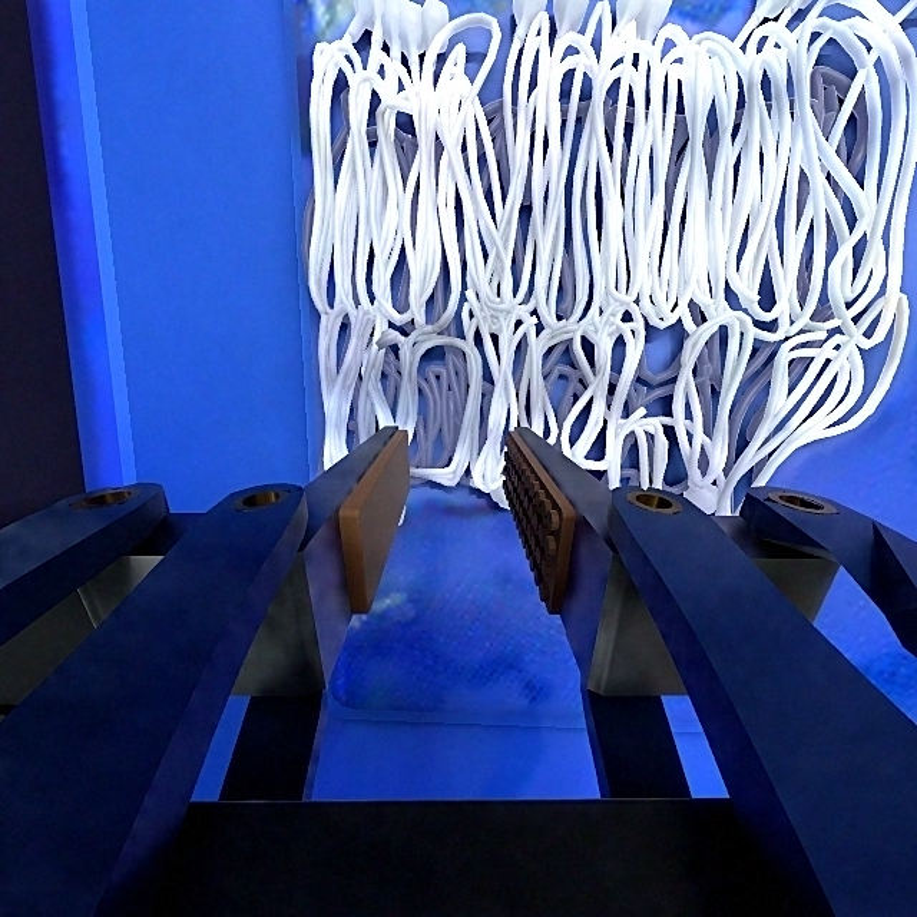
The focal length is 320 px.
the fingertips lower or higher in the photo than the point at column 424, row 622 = higher
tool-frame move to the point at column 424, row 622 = left 1.8 cm, then down 11.2 cm, then forward 4.5 cm
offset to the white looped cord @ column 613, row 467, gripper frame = right 7.6 cm, then down 2.0 cm, then forward 4.8 cm
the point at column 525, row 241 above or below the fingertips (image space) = above
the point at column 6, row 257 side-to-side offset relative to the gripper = left 20.9 cm
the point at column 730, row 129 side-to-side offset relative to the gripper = right 11.8 cm
